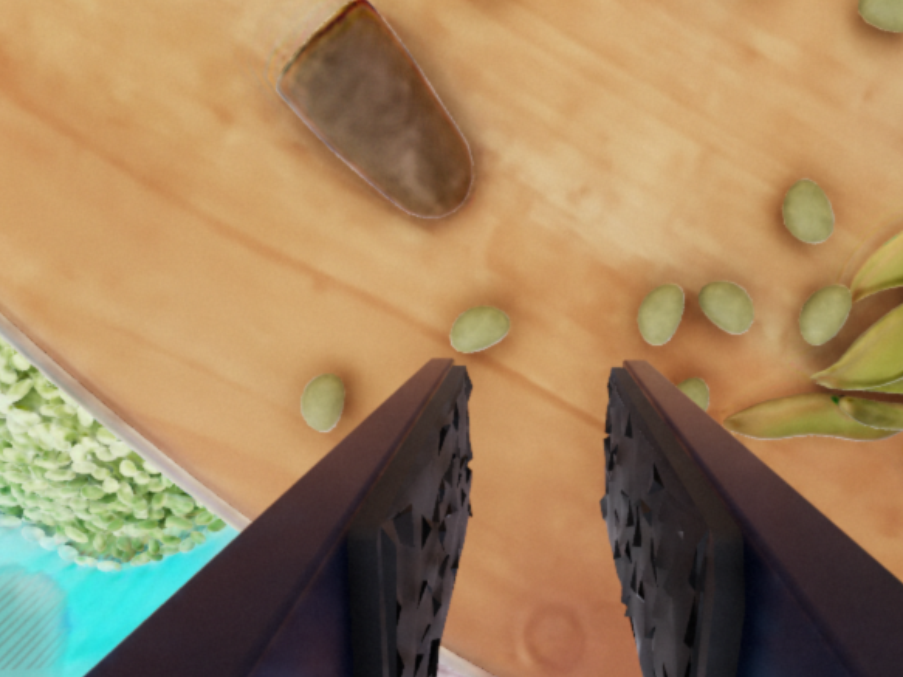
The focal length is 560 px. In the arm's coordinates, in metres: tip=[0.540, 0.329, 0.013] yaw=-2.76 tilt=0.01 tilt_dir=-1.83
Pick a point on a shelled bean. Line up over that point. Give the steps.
Shelled bean: pixel (318, 414)
Spot straight below the gripper: (535, 376)
Error right in the image ≈ -0.048 m
Error up in the image ≈ -0.007 m
Image right, in the arm's axes = (cos(yaw), sin(yaw)) = (cos(-2.76), sin(-2.76)) = (-0.928, -0.372)
Image up, in the arm's axes = (-sin(yaw), cos(yaw)) = (0.372, -0.928)
Move = error right * image right + error up * image up = -0.048 * (-0.928, -0.372) + (-0.007) * (0.372, -0.928) = (0.042, 0.024) m
Goal = tip + move = (0.540, 0.329) + (0.042, 0.024) = (0.582, 0.353) m
Distance to move = sqrt(0.042^2 + 0.024^2) = 0.048 m
Lined up before the move (within 0.02 m)? 0.048 >= 0.02, so no
